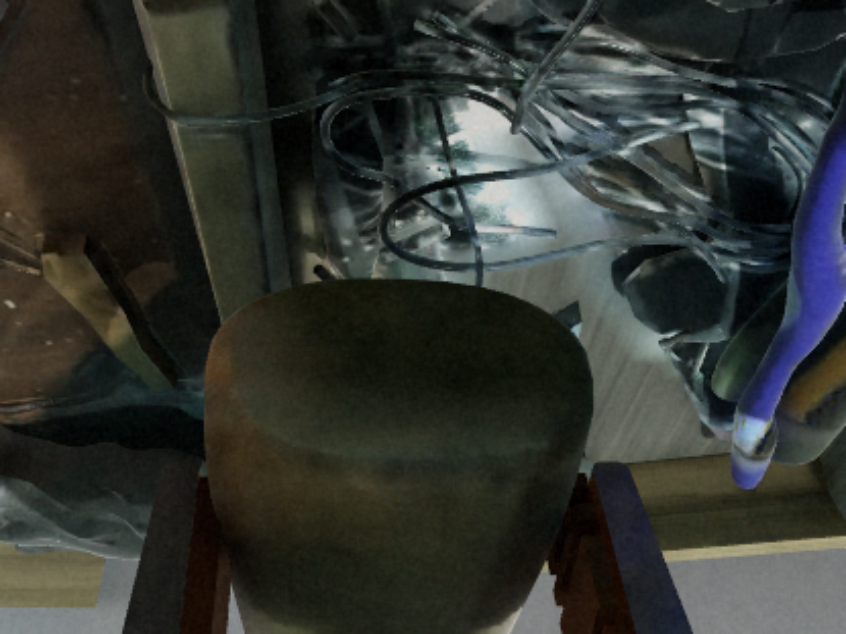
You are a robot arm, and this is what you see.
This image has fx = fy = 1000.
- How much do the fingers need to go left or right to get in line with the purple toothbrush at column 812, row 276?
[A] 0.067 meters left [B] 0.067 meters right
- [B] 0.067 meters right
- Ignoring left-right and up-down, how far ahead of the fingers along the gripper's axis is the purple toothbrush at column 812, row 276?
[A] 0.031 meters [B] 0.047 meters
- [B] 0.047 meters
